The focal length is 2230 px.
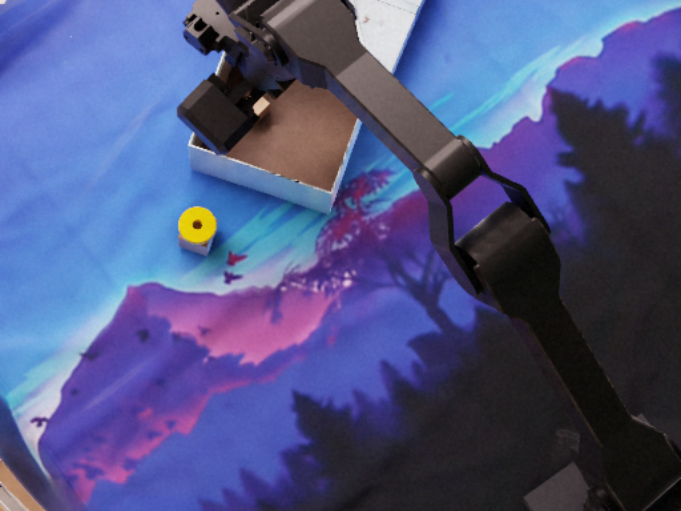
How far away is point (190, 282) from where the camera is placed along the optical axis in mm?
2150

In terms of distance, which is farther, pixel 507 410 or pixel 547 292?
pixel 507 410

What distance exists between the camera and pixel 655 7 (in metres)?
2.251

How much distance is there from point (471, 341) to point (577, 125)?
247 mm

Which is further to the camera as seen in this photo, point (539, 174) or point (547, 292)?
point (539, 174)

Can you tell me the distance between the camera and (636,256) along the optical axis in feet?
7.145

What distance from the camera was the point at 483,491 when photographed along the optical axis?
2107mm

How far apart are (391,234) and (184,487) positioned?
1.046 ft

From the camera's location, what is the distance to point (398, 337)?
2145 millimetres

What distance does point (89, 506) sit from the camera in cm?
208.6

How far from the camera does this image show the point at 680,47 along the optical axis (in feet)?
7.351

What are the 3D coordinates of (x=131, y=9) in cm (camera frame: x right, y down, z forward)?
(-20.9, -24.5, 222.5)

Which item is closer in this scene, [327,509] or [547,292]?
[547,292]

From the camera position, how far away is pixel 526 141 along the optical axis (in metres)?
2.206

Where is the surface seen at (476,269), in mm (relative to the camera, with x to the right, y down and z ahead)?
(111, 11, 1809)

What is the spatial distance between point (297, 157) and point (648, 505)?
504mm

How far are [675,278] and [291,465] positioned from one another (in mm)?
417
